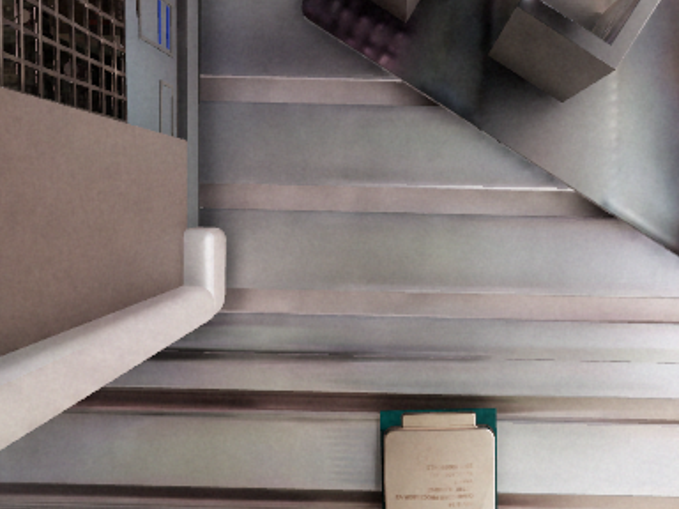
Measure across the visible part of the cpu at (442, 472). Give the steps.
Real size ≈ 4.4 cm
Opposite edges: (382, 474), (496, 472)
Size in the image = √((496 - 382)² + (474 - 472)²) = 114 px
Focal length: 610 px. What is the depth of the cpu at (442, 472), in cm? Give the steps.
Distance = focal length · real size / size in the image = 610 · 4.4 / 114 = 23.5 cm
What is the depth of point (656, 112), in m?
0.227
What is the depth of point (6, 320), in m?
0.118
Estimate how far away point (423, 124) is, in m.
0.231
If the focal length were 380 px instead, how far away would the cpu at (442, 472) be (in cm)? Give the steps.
Distance = focal length · real size / size in the image = 380 · 4.4 / 114 = 14.7 cm
